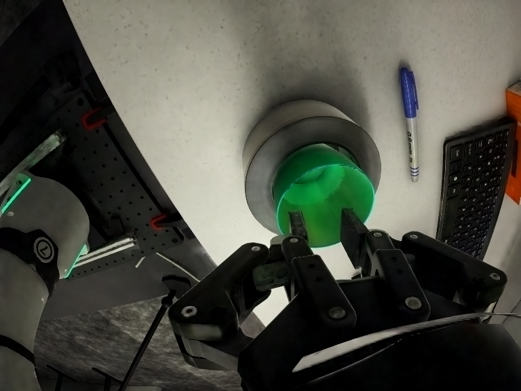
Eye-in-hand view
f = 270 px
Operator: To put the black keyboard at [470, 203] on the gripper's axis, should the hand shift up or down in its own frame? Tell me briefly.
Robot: Shift down.
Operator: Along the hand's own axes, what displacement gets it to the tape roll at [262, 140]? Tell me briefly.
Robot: You'd move 0.039 meters left, 0.049 meters up and 0.039 meters forward.
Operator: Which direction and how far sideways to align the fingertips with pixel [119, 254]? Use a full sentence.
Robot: In the left-right direction, pixel [119, 254] is displaced from the claw by 0.323 meters left.
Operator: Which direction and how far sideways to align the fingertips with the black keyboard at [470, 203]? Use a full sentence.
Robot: In the left-right direction, the black keyboard at [470, 203] is displaced from the claw by 0.260 meters right.
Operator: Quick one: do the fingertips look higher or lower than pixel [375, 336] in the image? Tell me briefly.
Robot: In the image, the fingertips appear higher than pixel [375, 336].
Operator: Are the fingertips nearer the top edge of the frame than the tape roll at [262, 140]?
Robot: No.
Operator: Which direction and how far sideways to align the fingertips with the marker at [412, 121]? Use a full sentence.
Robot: In the left-right direction, the marker at [412, 121] is displaced from the claw by 0.109 meters right.
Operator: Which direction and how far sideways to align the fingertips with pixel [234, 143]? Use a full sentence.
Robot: In the left-right direction, pixel [234, 143] is displaced from the claw by 0.066 meters left.
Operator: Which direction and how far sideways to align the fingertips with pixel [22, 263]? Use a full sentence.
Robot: In the left-right direction, pixel [22, 263] is displaced from the claw by 0.326 meters left.
